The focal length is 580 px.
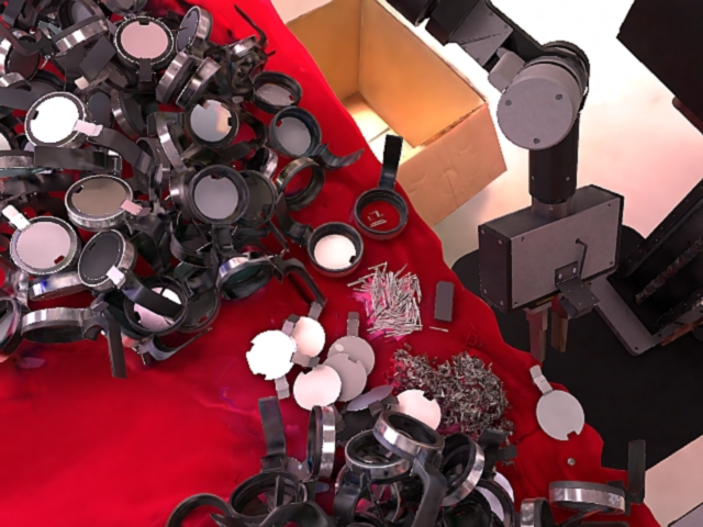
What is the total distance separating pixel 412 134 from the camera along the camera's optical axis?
1724 mm

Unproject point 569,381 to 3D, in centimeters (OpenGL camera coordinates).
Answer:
(42.0, -22.8, -111.6)

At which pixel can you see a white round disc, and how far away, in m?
(326, 258), 0.760 m

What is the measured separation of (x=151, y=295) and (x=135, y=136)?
0.239m

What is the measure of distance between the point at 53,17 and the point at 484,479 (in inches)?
34.65

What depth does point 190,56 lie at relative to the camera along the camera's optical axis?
0.772 meters

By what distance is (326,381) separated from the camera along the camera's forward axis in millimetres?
673

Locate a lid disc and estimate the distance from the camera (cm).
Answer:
(553, 419), 66.9 cm

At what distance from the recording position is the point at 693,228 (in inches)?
38.33

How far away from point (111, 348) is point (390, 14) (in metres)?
1.212

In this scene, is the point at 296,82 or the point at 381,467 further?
the point at 296,82

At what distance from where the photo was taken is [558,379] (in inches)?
44.00

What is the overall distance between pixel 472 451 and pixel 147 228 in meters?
0.424

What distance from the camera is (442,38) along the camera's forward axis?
1.528 feet

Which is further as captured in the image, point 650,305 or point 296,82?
point 650,305

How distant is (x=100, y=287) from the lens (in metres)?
0.656

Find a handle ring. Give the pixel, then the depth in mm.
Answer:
[566,496], 579 mm

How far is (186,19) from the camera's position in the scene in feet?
2.738

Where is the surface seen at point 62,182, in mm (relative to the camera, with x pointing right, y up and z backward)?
(-355, 99, -711)
